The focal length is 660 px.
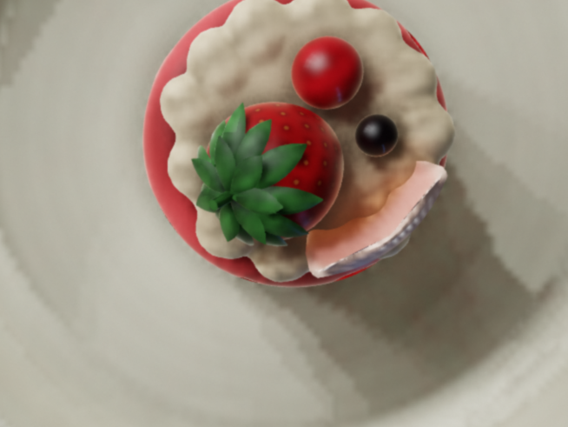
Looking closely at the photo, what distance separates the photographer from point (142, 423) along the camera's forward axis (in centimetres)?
17.5

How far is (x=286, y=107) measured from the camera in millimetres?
113

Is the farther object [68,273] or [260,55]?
[68,273]

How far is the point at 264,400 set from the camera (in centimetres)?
18.2

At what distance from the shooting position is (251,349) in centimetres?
18.2

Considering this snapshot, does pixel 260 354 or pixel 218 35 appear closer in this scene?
pixel 218 35

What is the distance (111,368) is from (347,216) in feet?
0.284

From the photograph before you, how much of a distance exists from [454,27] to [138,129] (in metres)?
0.086

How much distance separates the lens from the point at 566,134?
177 mm

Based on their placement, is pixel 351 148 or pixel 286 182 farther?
pixel 351 148

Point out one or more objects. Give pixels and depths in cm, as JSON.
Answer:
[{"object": "cake", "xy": [259, 165], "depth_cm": 10.4}]

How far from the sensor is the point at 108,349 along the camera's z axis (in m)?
0.176

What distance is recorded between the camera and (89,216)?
0.173 meters

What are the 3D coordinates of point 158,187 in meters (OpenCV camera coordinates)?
(-0.027, -0.006, 0.140)

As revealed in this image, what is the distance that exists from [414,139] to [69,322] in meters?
0.105

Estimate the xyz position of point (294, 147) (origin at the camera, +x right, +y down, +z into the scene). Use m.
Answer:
(0.002, -0.011, 0.106)

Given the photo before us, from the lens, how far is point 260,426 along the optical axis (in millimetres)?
181

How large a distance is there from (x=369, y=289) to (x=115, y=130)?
3.17 inches
